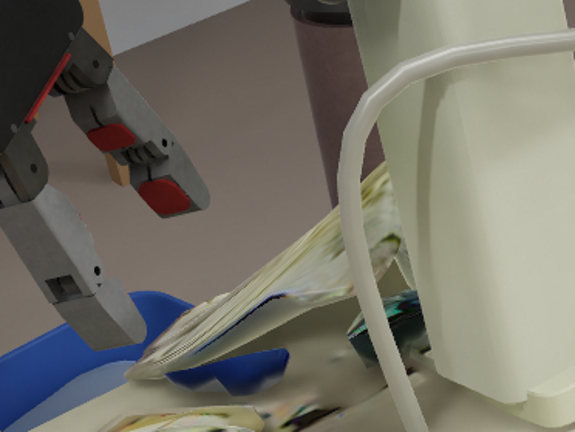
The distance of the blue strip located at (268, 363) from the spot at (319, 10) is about 0.46 m.
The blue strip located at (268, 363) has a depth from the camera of 1.21 m.
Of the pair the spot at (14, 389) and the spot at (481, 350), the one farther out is the spot at (14, 389).
